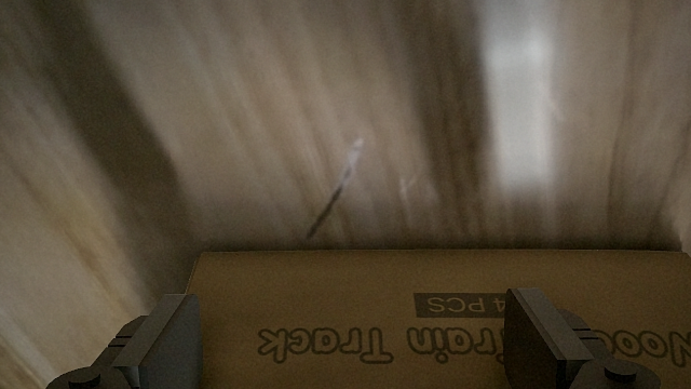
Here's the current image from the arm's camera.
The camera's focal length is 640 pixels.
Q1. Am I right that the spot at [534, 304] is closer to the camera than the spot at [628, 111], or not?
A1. yes

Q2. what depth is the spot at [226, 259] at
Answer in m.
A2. around 0.185 m

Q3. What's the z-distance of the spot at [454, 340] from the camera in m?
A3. around 0.159 m

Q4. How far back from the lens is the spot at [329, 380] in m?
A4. around 0.150 m

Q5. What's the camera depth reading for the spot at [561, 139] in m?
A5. around 0.167 m

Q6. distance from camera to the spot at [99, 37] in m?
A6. around 0.149 m

